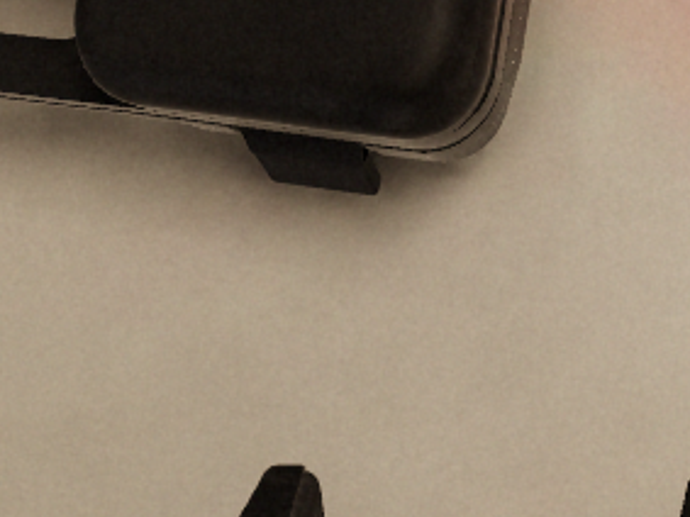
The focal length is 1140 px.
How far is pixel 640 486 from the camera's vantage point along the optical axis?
25.2 centimetres

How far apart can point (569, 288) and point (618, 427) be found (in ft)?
0.111

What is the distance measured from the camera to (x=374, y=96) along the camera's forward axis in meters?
0.218

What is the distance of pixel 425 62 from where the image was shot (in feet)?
0.705

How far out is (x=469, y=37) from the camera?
217mm

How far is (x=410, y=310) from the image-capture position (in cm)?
27.1

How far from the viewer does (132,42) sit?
23.3cm

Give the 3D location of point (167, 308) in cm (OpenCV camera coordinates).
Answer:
(-4.4, 1.3, 29.1)

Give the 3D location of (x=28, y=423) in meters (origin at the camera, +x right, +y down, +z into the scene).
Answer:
(-0.081, 0.043, 0.301)

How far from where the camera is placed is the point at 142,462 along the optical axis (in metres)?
0.290

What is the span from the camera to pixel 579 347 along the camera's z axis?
0.847 ft

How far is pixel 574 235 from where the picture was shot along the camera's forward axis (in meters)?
0.260

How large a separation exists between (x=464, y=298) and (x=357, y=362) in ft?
0.100

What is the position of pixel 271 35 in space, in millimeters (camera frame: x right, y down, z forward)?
(-14, -42, 224)
